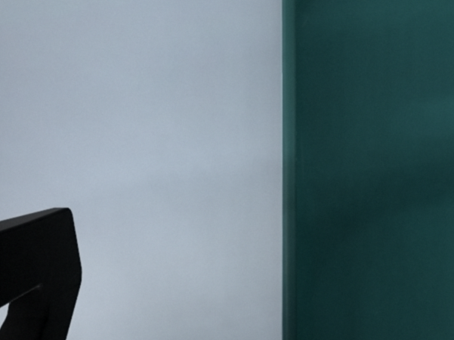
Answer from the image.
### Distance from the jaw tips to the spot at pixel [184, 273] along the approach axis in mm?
136 millimetres

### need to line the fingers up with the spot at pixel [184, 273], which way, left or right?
Left

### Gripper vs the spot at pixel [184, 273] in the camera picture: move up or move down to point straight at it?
Down

